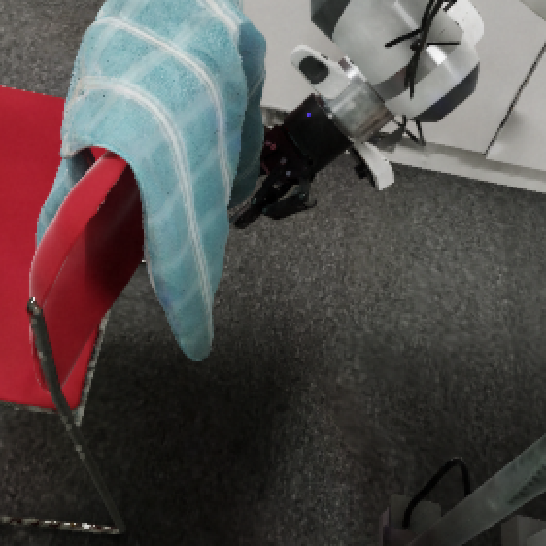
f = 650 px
[request] what depth is the blue cloth at pixel (133, 68) at
A: 6.2 centimetres B: 45.7 centimetres C: 12.0 centimetres D: 23.4 centimetres
[reply] B
[request] Pixel (78, 243) is less than 100 centimetres from camera, true?
A: No B: Yes
[reply] B
[request] Pixel (504, 358) — depth?
A: 127.2 centimetres B: 61.4 centimetres
[reply] A
